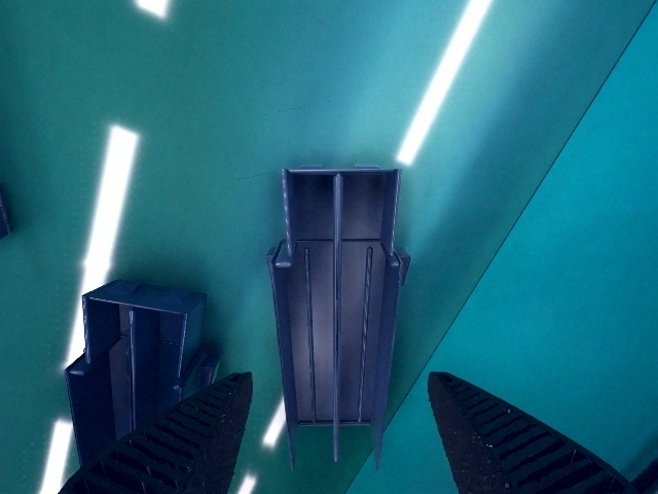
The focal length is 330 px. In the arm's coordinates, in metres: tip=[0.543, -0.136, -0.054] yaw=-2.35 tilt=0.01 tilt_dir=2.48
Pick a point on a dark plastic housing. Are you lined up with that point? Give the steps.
Dark plastic housing: pixel (320, 326)
Spot straight below the gripper: (339, 352)
Error right in the image ≈ -0.008 m
Error up in the image ≈ -0.002 m
Image right, in the arm's axes = (cos(yaw), sin(yaw)) = (cos(-2.35), sin(-2.35)) = (-0.703, -0.711)
Image up, in the arm's axes = (-sin(yaw), cos(yaw)) = (0.711, -0.703)
Move = error right × image right + error up × image up = -0.008 × (-0.703, -0.711) + (-0.002) × (0.711, -0.703) = (0.004, 0.007) m
Target = tip + move = (0.543, -0.136) + (0.004, 0.007) = (0.547, -0.129) m
Distance to move = √(0.004² + 0.007²) = 0.008 m
Lined up (within 0.02 m)? 0.008 < 0.02, so yes
